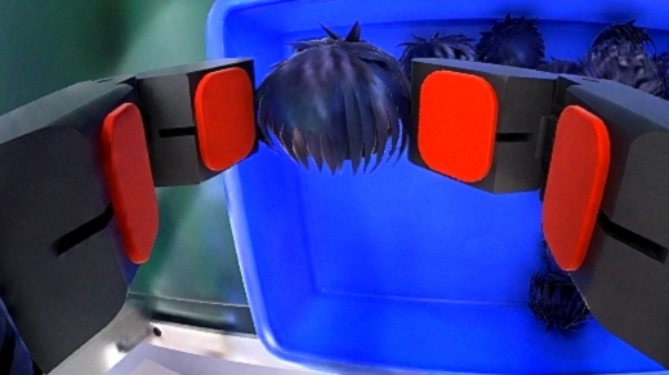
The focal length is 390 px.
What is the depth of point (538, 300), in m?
0.29
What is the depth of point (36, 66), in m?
0.44
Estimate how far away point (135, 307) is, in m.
0.52
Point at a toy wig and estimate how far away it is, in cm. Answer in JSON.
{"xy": [356, 81], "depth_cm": 12.6}
